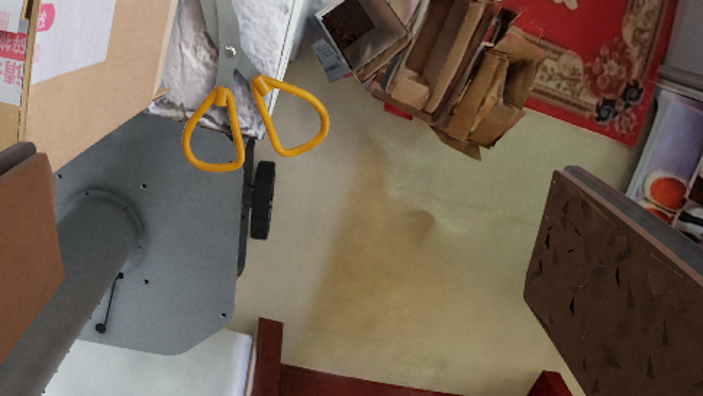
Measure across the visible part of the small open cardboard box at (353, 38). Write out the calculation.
Actual size ≈ 15.9 cm
Opposite edges: (319, 62), (394, 10)
Size in the image = √((394 − 319)² + (62 − 10)²) = 91 px
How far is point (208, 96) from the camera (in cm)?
41.3
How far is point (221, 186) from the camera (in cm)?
94.7
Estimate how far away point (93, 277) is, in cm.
77.3
